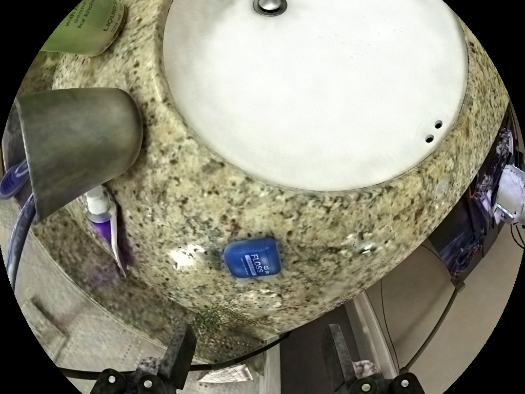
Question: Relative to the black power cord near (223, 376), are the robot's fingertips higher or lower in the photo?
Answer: Higher.

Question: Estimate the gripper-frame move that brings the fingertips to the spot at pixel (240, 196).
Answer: 17 mm to the left / 60 mm up / 82 mm forward.

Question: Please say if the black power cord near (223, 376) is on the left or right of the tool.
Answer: Left.

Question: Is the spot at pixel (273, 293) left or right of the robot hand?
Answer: Right.

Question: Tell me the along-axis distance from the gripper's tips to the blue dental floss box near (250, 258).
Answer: 74 mm.

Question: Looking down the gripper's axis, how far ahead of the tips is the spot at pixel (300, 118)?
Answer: 173 mm.

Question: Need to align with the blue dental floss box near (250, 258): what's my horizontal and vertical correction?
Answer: 8 mm to the left / 3 mm up.

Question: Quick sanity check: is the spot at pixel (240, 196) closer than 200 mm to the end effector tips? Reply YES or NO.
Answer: YES.

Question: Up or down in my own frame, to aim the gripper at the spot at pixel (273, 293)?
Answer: Down.

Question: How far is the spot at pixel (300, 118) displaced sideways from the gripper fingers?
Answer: 52 mm to the right.

